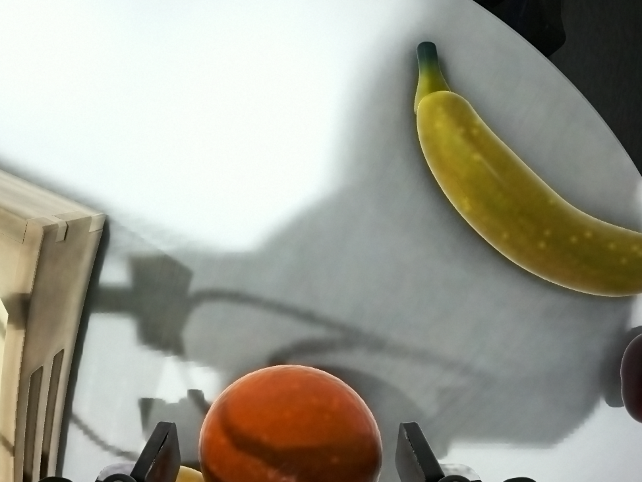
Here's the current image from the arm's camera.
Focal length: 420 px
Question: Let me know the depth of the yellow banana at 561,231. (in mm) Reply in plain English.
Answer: That's 146 mm.

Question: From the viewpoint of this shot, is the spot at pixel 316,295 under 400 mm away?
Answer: Yes.

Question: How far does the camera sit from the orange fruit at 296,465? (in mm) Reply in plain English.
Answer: 121 mm from the camera.

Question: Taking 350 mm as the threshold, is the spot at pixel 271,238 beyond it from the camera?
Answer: No.

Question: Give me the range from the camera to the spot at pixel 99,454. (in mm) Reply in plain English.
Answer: Around 186 mm.

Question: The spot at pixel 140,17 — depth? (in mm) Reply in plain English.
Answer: Estimated at 157 mm.

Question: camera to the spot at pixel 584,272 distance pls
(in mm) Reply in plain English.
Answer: It's roughly 156 mm from the lens.

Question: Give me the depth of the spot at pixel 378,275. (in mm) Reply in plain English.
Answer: It's roughly 183 mm from the lens.

